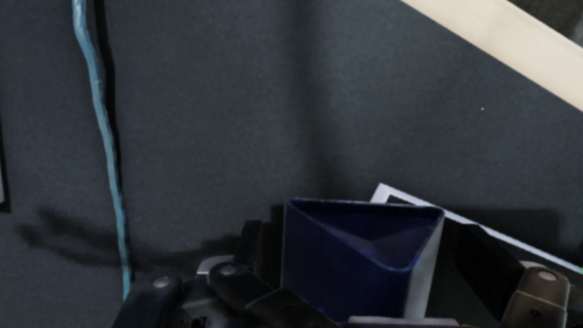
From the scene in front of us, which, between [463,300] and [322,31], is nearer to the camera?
[322,31]

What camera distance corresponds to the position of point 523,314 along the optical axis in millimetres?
87

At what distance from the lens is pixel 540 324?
8.4 cm

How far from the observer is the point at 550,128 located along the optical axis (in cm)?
16.8

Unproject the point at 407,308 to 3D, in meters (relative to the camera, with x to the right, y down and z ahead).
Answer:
(0.038, 0.048, 0.118)

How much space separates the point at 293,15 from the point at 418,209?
103mm

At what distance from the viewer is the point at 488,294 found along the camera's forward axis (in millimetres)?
130

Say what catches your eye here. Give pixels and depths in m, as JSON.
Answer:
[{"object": "blue cable", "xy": [81, 18], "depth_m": 0.143}]

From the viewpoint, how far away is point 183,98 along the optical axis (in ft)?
0.543

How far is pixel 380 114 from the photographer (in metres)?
0.167

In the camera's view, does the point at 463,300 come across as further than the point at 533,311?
Yes

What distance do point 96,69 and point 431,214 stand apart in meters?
0.159

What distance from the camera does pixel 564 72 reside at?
164mm

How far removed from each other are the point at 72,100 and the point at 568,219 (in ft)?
0.824

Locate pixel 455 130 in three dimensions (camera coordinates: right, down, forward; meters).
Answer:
(0.078, -0.016, 0.169)

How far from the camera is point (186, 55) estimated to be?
0.160 metres

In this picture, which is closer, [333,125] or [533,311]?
[533,311]

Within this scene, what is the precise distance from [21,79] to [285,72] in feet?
0.397
